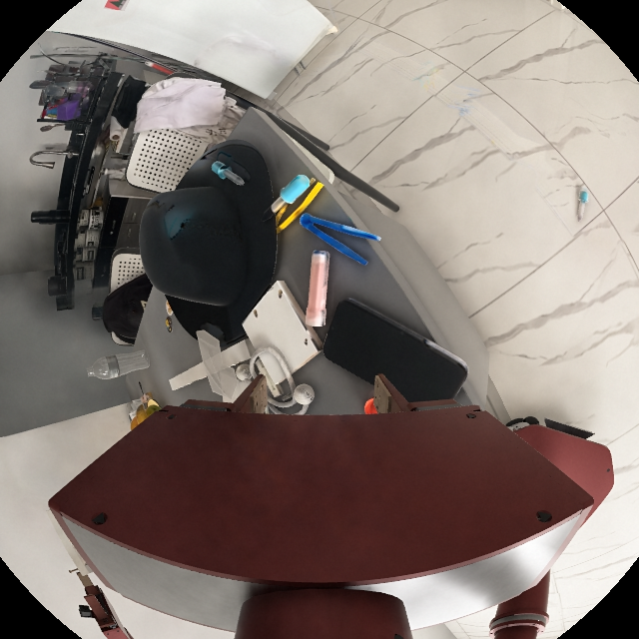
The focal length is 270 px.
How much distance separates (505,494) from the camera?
4.8 cm

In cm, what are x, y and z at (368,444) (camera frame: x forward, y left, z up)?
(8.2, -1.6, -4.1)

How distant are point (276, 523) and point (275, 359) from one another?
0.341m

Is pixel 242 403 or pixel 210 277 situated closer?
pixel 242 403

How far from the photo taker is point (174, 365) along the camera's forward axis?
638 mm

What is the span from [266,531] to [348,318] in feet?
0.897

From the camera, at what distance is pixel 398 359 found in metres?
0.281

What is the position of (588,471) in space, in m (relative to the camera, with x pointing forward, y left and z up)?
(0.459, -0.840, -0.475)

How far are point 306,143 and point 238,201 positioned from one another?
0.436 meters

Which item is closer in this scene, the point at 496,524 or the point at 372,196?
the point at 496,524

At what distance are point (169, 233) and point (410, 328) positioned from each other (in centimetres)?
33.6

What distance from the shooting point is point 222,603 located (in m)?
0.035

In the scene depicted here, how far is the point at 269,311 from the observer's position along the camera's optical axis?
378 mm

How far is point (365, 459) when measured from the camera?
0.074 m

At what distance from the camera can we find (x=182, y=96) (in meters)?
0.536

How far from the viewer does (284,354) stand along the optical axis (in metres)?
0.372

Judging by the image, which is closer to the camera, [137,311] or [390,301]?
[390,301]

